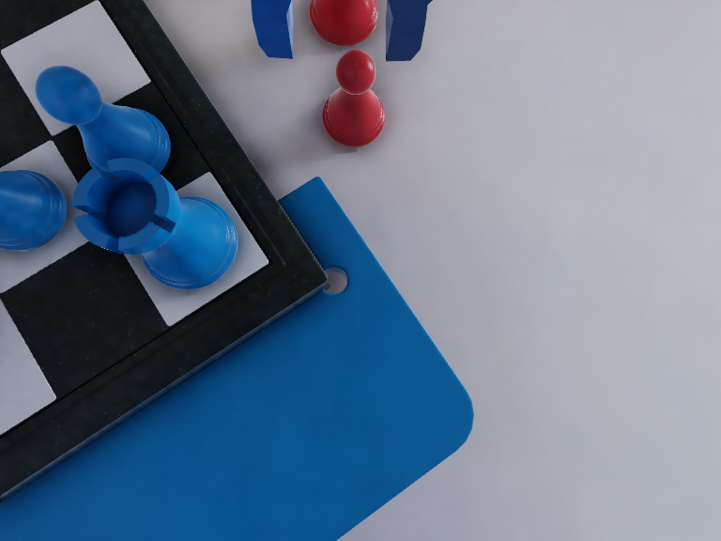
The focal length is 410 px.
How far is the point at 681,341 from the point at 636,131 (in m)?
0.051

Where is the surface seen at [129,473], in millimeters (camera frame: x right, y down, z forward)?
(-43, 38, 77)

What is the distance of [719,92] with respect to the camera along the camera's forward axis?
104 mm

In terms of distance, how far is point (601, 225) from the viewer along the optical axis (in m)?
0.098

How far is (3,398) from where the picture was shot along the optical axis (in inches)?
2.80

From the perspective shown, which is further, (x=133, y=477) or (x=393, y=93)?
(x=393, y=93)

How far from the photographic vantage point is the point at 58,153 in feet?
0.256

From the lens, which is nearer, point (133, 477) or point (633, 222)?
point (133, 477)

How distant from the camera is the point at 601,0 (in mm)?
107

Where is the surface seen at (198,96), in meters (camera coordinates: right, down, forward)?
(-0.032, -0.035, 0.082)

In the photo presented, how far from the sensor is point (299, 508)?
0.078m

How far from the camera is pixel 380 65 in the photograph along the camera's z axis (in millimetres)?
102

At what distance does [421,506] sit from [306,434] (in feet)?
0.100

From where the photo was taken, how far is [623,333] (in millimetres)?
94

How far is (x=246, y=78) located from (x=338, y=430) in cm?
8.4

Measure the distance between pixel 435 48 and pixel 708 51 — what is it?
71 mm
